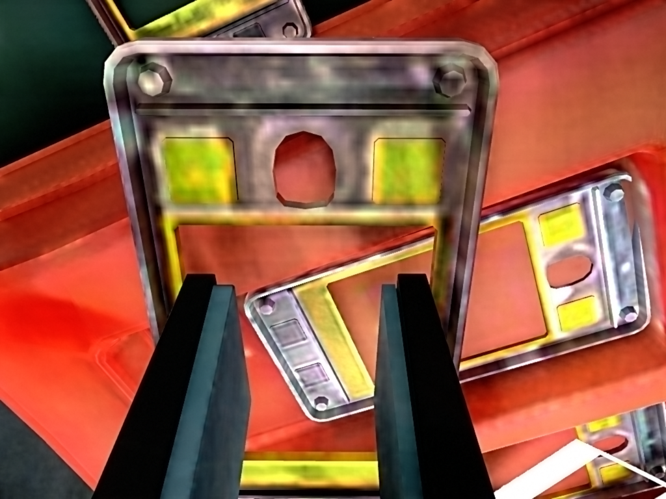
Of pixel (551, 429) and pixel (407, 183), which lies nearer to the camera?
pixel (407, 183)
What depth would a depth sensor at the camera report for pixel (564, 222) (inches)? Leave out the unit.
5.1
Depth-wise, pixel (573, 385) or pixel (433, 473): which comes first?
pixel (433, 473)
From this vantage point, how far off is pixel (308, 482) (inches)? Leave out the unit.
4.2
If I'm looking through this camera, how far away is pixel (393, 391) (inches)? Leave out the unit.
2.6
